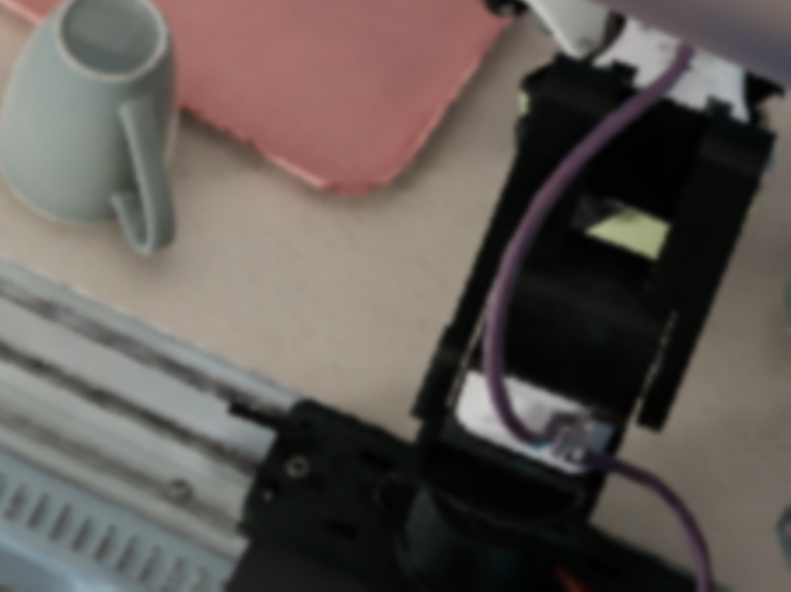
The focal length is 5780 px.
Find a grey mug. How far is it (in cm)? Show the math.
Location: (106, 117)
Edge pixels: (0, 115), (177, 120)
Span in the image = sqrt((177 - 0)^2 + (120 - 115)^2) = 177 px
Real span: about 8.2 cm
Depth = focal length * real span / span in the image = 5780 * 8.2 / 177 = 267.8 cm
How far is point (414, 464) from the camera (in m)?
2.494
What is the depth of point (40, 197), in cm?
264.6
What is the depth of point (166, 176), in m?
2.599
